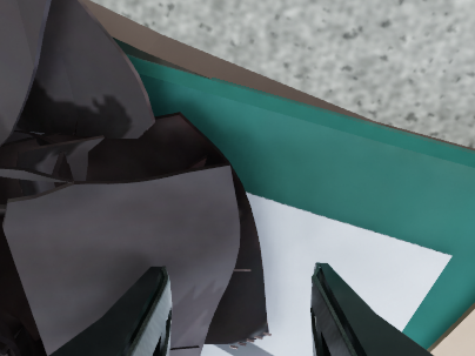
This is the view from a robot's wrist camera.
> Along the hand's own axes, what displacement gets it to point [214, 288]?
0.009 meters left, then 0.016 meters down, then 0.018 meters forward
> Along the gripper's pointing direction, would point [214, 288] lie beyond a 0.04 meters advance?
no
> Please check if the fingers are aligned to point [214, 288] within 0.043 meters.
yes
